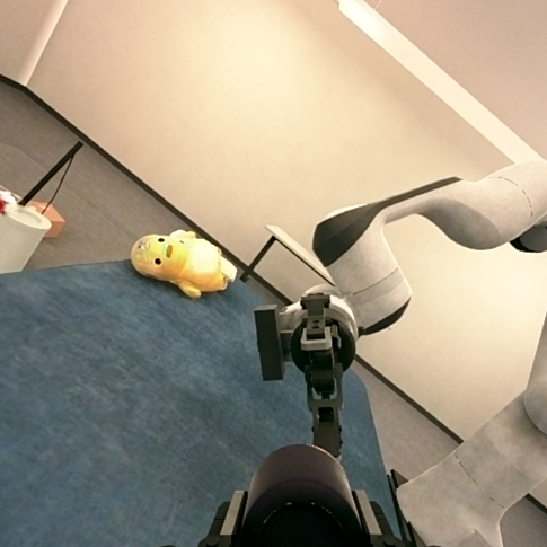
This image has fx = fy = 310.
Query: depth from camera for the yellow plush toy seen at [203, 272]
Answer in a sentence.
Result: Measured from the camera, the yellow plush toy seen at [203, 272] is 677 millimetres away.
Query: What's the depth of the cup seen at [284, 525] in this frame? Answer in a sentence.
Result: From the viewpoint of this photo, the cup seen at [284, 525] is 132 millimetres away.
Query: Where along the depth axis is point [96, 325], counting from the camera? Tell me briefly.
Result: Point [96, 325] appears at a camera distance of 453 millimetres.
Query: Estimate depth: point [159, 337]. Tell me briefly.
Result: The distance between the lens and point [159, 337] is 518 millimetres.
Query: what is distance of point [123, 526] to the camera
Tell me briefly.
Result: Judging by eye, point [123, 526] is 263 millimetres from the camera.
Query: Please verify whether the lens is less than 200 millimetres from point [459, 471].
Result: No
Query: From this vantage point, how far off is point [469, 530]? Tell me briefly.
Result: Measured from the camera, point [469, 530] is 454 millimetres away.
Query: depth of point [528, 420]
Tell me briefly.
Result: The camera is separated from point [528, 420] by 503 millimetres.
